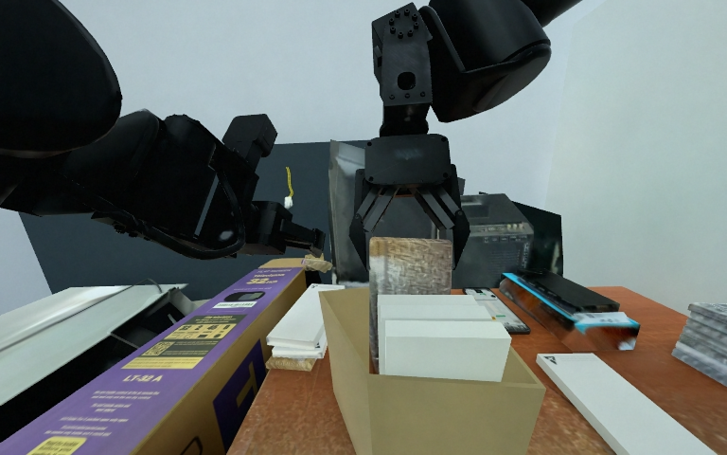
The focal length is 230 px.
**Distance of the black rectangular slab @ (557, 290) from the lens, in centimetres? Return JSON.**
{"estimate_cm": 43.0}

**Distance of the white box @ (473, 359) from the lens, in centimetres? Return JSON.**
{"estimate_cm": 15.8}

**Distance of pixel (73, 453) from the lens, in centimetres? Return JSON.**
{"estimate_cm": 20.0}

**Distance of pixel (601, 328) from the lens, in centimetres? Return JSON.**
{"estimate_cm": 35.7}

